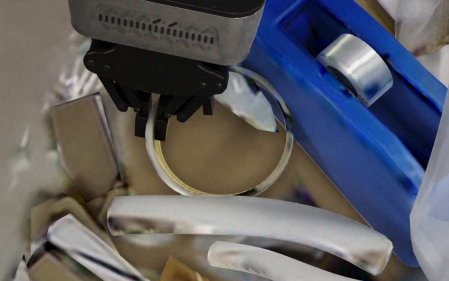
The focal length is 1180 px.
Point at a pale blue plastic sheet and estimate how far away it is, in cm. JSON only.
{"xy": [239, 100], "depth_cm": 77.9}
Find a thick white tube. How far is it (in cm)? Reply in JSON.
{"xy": [357, 245], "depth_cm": 73.1}
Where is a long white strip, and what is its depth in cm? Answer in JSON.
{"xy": [71, 244], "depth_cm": 76.9}
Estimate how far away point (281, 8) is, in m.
0.76
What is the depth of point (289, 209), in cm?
74.7
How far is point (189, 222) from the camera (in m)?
0.75
